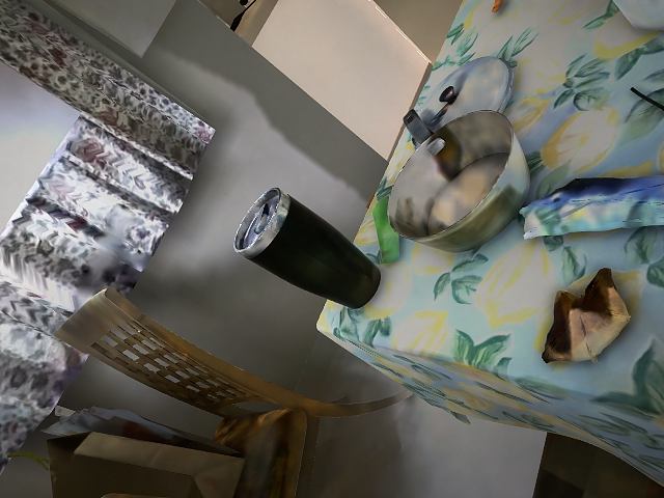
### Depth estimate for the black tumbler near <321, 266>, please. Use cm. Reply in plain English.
That's 53 cm.

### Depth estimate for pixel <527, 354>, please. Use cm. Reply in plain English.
That's 39 cm.

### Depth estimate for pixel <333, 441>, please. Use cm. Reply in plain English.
That's 164 cm.

